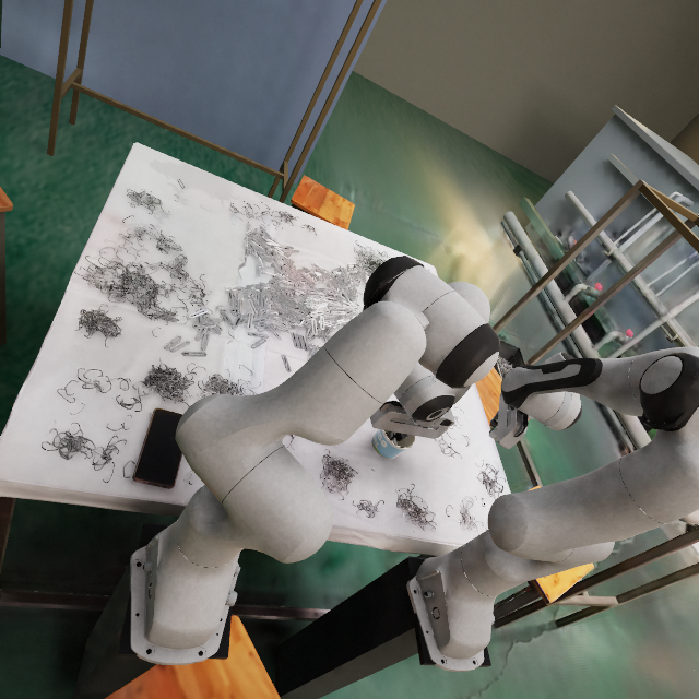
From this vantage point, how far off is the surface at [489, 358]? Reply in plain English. Looks like 66 cm.
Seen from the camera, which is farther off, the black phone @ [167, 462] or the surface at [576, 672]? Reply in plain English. My answer is the surface at [576, 672].
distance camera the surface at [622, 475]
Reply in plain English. About 76 cm from the camera.
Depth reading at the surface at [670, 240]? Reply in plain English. Roughly 218 cm from the viewpoint.
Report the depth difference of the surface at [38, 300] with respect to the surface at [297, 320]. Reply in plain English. Roughly 55 cm farther from the camera.
